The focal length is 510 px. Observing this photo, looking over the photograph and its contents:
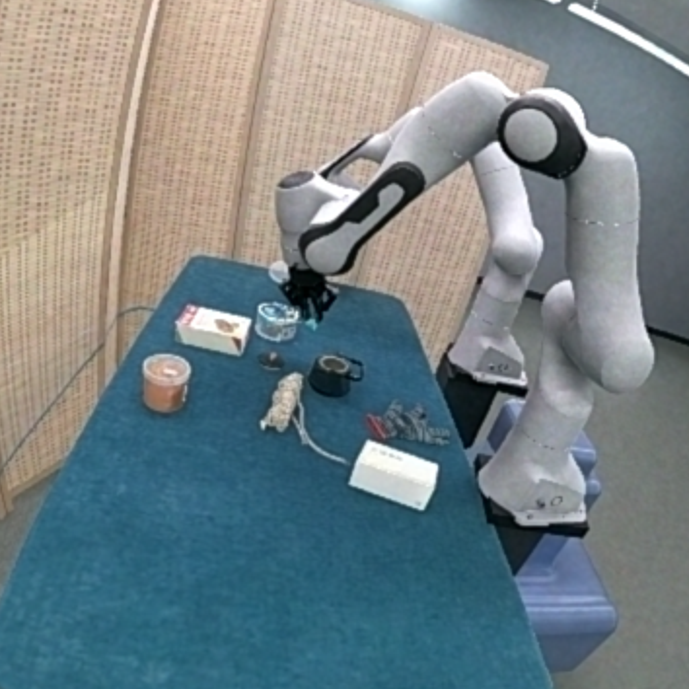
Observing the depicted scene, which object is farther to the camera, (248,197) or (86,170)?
(248,197)

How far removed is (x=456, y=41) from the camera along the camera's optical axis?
1689 mm

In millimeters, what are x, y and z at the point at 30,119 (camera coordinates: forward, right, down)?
(952, -727, -514)

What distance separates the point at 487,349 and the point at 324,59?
117.6cm

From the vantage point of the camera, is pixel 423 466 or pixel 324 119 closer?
pixel 423 466

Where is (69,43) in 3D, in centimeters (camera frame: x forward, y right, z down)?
(93.8, -64.9, -69.8)

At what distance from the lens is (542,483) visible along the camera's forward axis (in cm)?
79.8

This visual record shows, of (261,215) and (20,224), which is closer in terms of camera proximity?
(20,224)

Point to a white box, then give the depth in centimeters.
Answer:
[378,473], 80.9 centimeters

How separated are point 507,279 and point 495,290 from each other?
5.3cm

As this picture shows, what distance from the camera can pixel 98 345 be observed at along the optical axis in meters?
1.506

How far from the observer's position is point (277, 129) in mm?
1719

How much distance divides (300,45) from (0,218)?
3.762 feet

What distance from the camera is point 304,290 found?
104.9 cm

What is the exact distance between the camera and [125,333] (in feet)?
6.729

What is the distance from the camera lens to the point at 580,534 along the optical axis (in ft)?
2.714

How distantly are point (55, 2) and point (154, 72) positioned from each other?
0.752 meters

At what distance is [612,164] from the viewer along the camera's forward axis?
0.577 m
